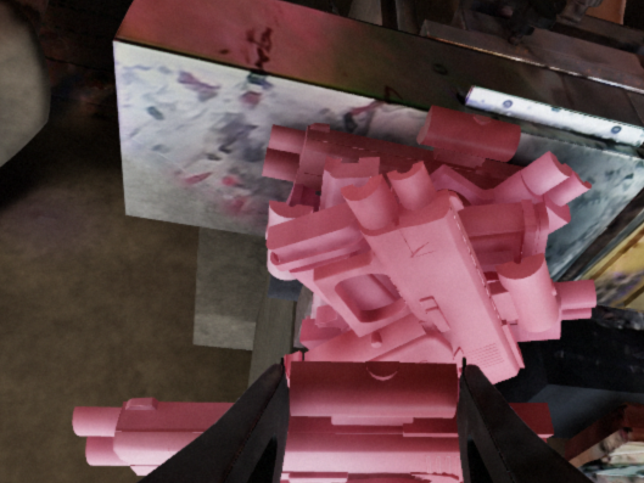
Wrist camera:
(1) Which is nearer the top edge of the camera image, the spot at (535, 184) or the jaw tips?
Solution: The spot at (535, 184).
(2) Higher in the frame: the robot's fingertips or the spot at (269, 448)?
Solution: The robot's fingertips.
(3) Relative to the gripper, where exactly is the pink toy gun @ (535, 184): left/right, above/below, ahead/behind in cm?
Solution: Right 7.2 centimetres, then up 0.8 centimetres, then forward 11.5 centimetres.
